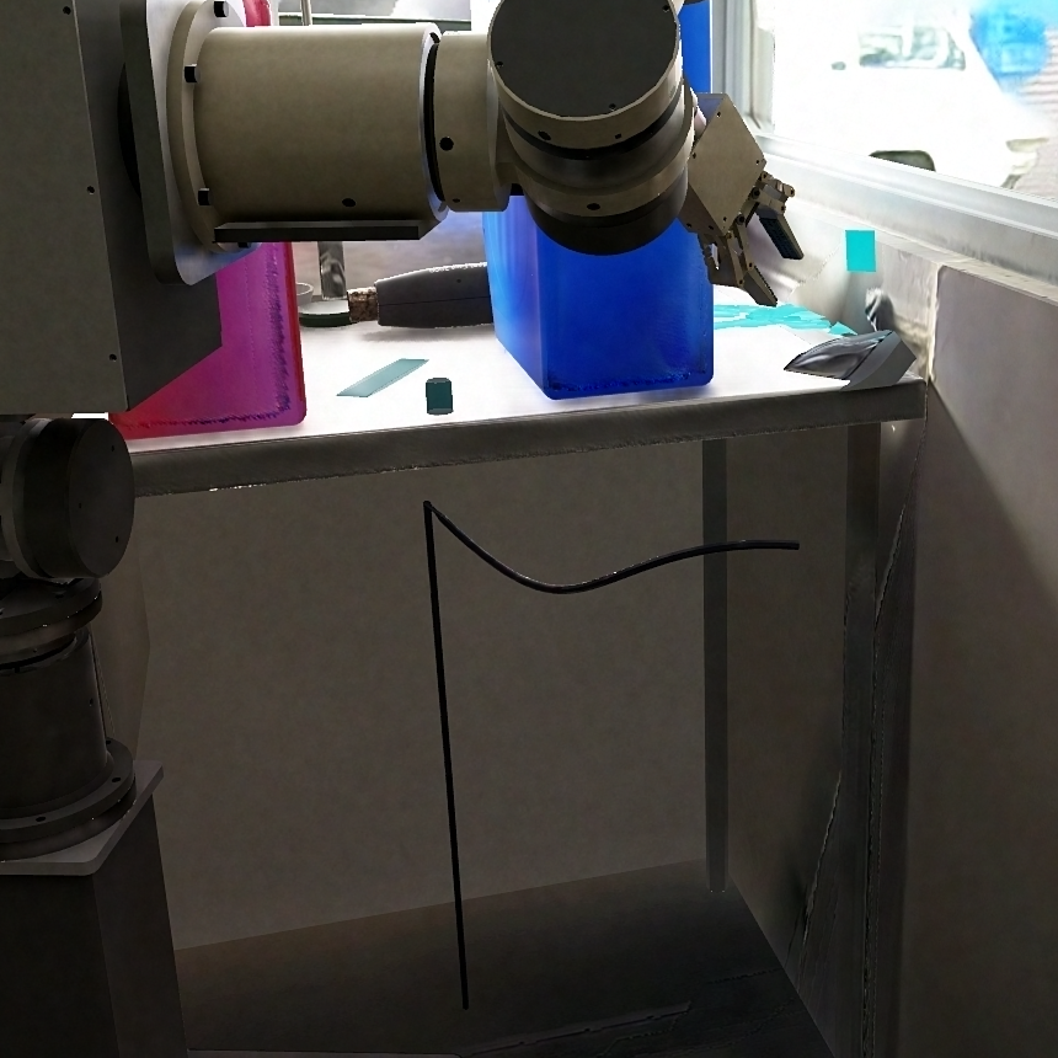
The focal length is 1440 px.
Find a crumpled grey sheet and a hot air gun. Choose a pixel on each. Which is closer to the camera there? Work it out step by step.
Crumpled grey sheet: at (879, 361), depth ≈ 132.3 cm
Hot air gun: at (441, 302), depth ≈ 155.7 cm
Comparison: 132.3 < 155.7
Closer: crumpled grey sheet
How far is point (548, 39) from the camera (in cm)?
79.8
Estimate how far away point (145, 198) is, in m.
0.820
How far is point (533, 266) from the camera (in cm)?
127.5
